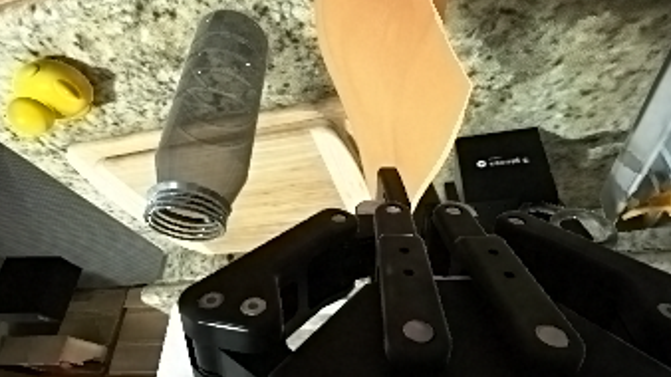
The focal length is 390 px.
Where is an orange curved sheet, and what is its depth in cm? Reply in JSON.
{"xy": [362, 42], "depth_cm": 14.2}
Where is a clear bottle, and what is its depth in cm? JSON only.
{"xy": [201, 179], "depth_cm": 26.7}
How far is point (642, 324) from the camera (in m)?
0.088
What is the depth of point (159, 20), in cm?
36.4
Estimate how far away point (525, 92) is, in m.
0.424
